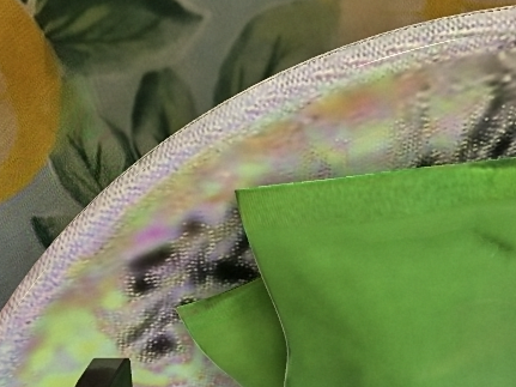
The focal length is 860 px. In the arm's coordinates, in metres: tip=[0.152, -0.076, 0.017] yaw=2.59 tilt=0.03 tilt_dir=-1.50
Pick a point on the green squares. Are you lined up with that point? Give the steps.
Green squares: at (413, 301)
Where the gripper would land: (340, 340)
Gap right in the image ~ 0.017 m
Gap up in the image ~ 0.012 m
Image right, in the arm's axes = (cos(yaw), sin(yaw)) = (cos(2.59), sin(2.59)) = (-0.852, 0.524)
Image up, in the arm's axes = (-sin(yaw), cos(yaw)) = (-0.524, -0.852)
Move = gap right * image right + gap up * image up = 0.017 * (-0.852, 0.524) + 0.012 * (-0.524, -0.852) = (-0.021, -0.001) m
Goal = tip + move = (0.152, -0.076) + (-0.021, -0.001) = (0.131, -0.077) m
Distance to move = sqrt((-0.021)**2 + (-0.001)**2) = 0.021 m
Lined up (within 0.02 m)? 0.021 >= 0.02, so no
